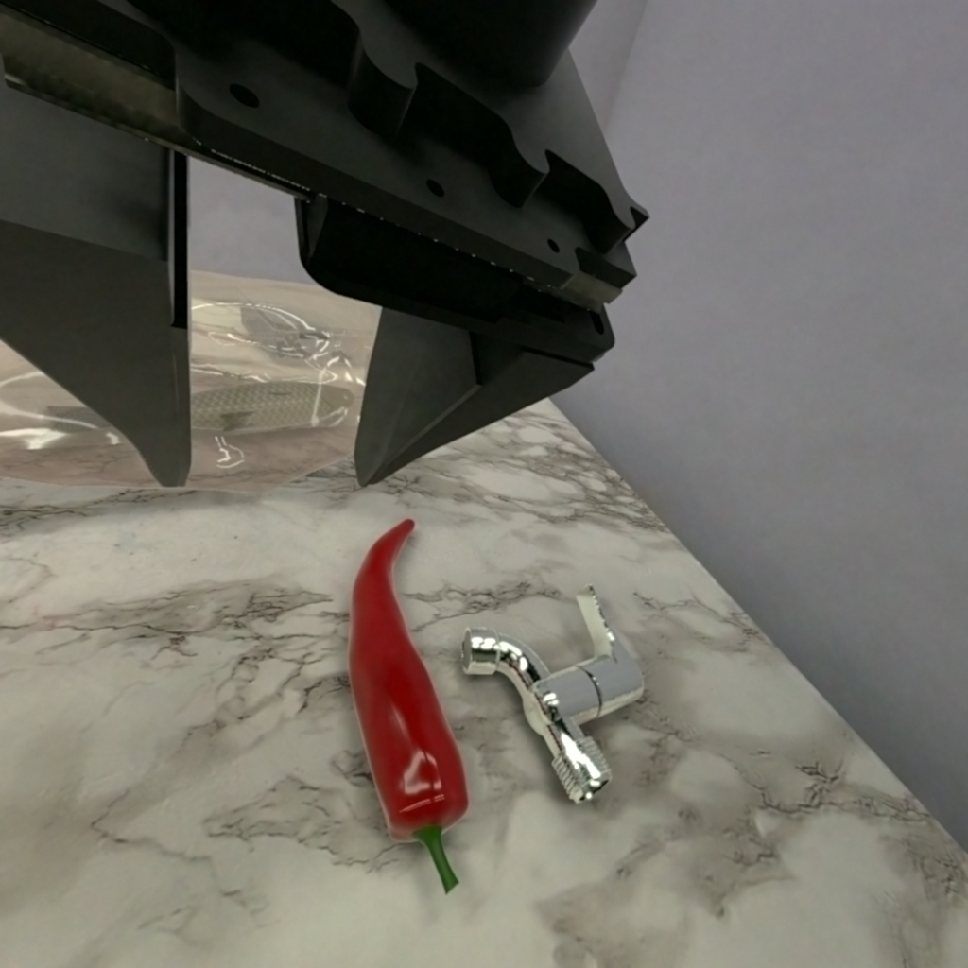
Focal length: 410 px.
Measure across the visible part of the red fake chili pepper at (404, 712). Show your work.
Actual size ~ 13.9 cm
Edges: (371, 547), (435, 868)
Size in the image = sqrt((435 - 371)**2 + (868 - 547)**2) = 327 px
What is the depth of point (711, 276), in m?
0.407
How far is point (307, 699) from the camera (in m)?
0.179
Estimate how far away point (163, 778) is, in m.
0.145
